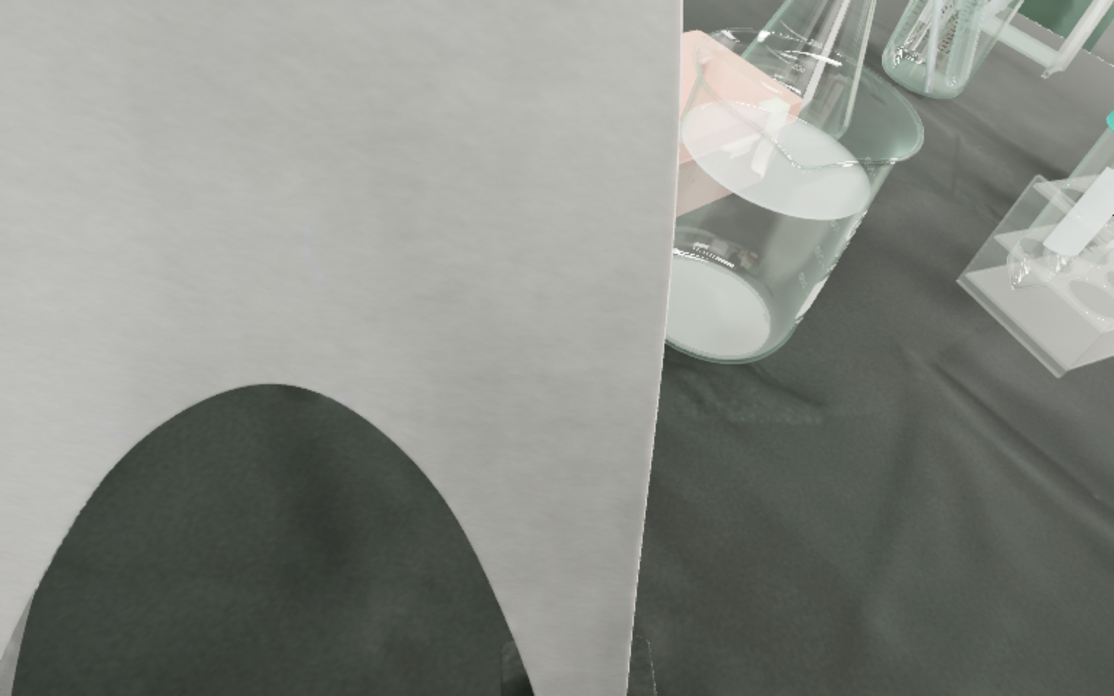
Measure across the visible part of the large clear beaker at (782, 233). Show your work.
Physical size ~ 13.6 cm
Endpoints: (759, 359), (817, 43)
Apparent size = sqrt((817 - 759)**2 + (359 - 43)**2) = 321 px
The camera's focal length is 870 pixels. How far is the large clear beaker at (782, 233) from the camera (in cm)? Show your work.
Depth = focal length * physical size / apparent size = 870 * 13.6 / 321 = 36.9 cm
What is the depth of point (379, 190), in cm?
6.3
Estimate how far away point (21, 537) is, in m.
0.090
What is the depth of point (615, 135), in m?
0.060
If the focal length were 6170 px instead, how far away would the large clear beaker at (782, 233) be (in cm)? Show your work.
Depth = focal length * physical size / apparent size = 6170 * 13.6 / 321 = 261.4 cm
